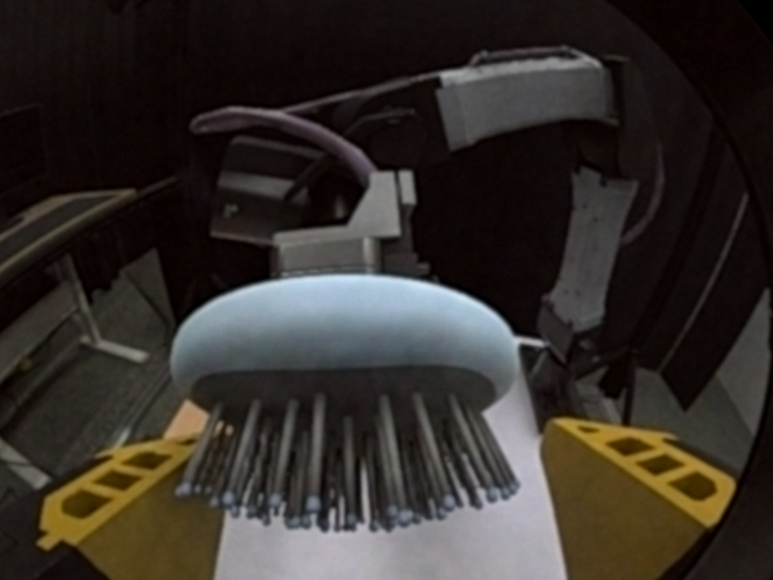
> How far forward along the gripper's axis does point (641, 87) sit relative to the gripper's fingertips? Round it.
19 cm
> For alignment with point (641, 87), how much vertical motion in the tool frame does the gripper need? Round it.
up 18 cm
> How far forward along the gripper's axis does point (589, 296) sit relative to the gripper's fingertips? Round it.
27 cm
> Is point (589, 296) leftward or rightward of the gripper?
right
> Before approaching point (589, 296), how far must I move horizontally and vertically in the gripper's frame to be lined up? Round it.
right 26 cm and down 5 cm
